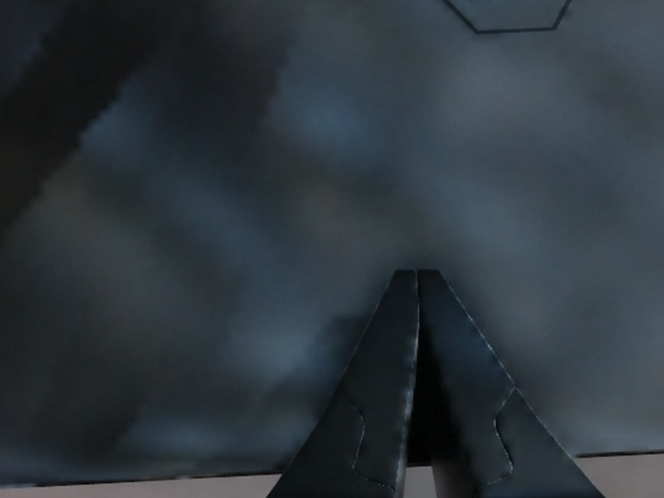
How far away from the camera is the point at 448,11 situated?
0.170m

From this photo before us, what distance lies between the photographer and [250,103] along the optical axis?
16.0 cm

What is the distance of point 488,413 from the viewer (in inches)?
3.51

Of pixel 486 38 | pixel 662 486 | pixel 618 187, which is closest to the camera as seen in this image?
pixel 618 187

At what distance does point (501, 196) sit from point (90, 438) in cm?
9.8

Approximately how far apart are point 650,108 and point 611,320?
2.27 inches

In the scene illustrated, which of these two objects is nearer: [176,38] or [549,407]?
[549,407]

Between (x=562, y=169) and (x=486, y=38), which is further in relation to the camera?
(x=486, y=38)

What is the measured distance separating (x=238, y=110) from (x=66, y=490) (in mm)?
177

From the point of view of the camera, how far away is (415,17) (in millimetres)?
170

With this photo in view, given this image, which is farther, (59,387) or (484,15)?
(484,15)

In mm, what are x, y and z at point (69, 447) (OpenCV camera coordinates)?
(-49, 38, 126)

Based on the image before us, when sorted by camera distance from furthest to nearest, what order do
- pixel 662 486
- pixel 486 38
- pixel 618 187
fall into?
pixel 662 486 > pixel 486 38 > pixel 618 187

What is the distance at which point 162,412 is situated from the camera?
0.127 m

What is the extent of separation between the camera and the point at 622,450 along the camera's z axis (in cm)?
11.6

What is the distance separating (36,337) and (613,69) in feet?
0.481

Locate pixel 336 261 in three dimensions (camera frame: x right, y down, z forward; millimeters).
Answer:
(1, 3, 138)

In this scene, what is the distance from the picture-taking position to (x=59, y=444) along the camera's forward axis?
12.6 cm

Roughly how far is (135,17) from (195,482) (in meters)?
0.170

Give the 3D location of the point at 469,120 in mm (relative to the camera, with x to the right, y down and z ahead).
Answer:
(33, -31, 153)

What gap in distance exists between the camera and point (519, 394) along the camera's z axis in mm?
92

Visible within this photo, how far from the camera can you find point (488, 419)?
0.289 ft

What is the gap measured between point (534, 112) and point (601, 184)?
2.5 centimetres
